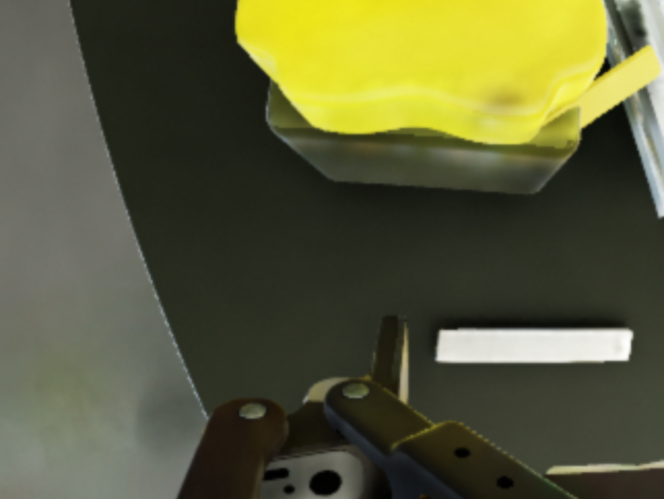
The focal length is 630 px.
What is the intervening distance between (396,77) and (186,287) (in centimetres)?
11.7

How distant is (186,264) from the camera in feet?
0.639

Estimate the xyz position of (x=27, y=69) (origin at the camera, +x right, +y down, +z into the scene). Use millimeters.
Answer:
(-732, -420, 1330)

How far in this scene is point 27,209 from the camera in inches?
51.56

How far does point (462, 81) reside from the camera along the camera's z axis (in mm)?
100

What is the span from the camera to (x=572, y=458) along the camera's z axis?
0.567ft

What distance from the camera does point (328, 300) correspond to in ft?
0.613

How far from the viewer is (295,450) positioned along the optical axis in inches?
4.20

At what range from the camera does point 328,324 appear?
18.7 cm

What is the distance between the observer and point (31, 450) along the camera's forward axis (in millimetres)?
1288

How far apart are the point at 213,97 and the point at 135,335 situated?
1141 millimetres

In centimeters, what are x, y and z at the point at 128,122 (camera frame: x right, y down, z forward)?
(-6.9, -4.2, 20.1)

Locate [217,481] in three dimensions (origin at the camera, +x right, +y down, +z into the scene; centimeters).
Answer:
(-1.8, 3.5, 9.0)

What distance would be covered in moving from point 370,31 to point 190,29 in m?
0.117

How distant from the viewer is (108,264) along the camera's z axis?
1268mm

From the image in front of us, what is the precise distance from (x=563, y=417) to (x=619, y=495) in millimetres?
98
